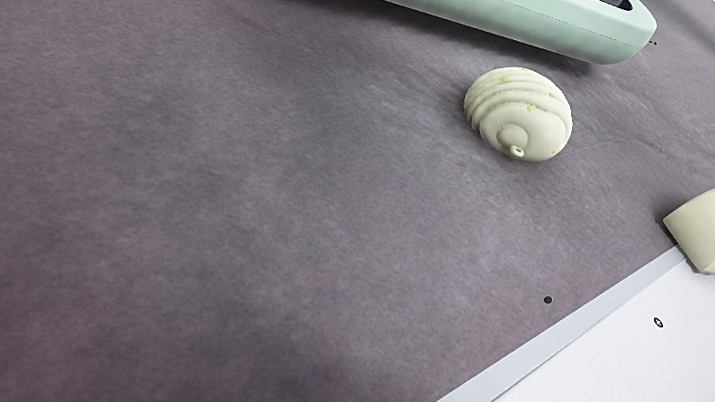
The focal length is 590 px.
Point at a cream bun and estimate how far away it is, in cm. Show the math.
Location: (515, 119)
Edge pixels: (471, 86), (568, 139)
Apparent span = sqrt((568 - 471)^2 + (139 - 86)^2) = 111 px
Physical span: about 5.8 cm
Distance from the camera = focal length * physical span / apparent span = 590 * 5.8 / 111 = 30.8 cm
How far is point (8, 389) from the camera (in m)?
0.129
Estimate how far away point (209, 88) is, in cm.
22.9
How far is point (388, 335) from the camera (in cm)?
18.7
